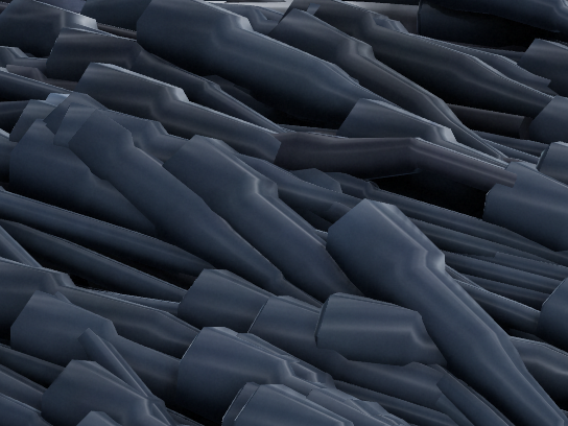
What's the camera's distance to the spot at (76, 173) (cm)? Round it. Digits only.
Answer:
75
What's the camera's distance to the spot at (158, 261) (cm)? Round it. Digits only.
Answer:
74
Camera distance of the spot at (96, 235) (cm)? Round it. Digits only.
Answer:
75
The spot at (21, 166) — depth (cm)? Round it. Digits only.
Answer:
76
Depth to the spot at (363, 251), please. [cm] Round it. Digits only.
Answer:
73
